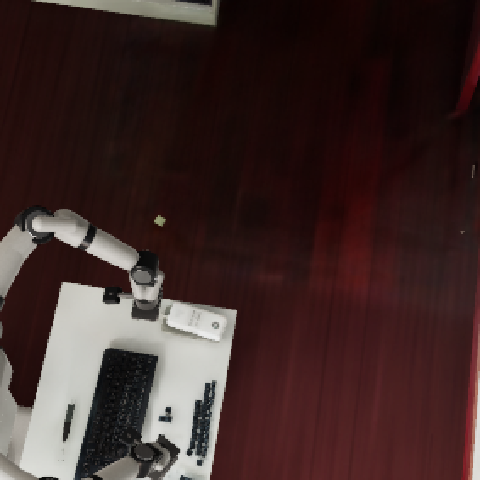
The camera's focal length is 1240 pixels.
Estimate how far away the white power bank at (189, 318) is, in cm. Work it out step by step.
True size: about 15.0 cm
Edges: (169, 312), (223, 329)
Size in pixels = sqrt((223 - 169)^2 + (329 - 312)^2) = 57 px
Distance = focal length * true size / size in pixels = 1240 * 15.0 / 57 = 326.3 cm
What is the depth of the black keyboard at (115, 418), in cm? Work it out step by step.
True size: about 14.1 cm
Edges: (89, 412), (142, 425)
Size in pixels = sqrt((142 - 89)^2 + (425 - 412)^2) = 55 px
Distance = focal length * true size / size in pixels = 1240 * 14.1 / 55 = 317.9 cm
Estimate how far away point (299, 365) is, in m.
4.036
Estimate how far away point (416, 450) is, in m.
3.934
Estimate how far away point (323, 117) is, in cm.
437.9
